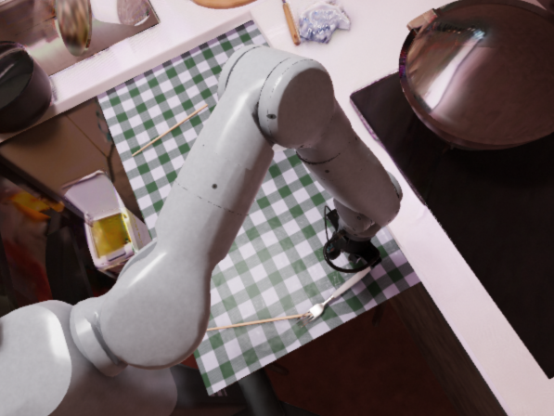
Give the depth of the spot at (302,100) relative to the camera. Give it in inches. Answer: roughly 19.8 inches
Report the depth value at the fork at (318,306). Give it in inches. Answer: roughly 40.0 inches
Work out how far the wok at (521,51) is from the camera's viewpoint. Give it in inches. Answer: roughly 34.7 inches
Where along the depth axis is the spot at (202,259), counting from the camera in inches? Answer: roughly 20.4 inches
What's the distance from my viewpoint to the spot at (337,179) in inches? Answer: roughly 25.6 inches
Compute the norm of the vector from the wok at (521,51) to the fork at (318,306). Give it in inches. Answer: roughly 25.4 inches
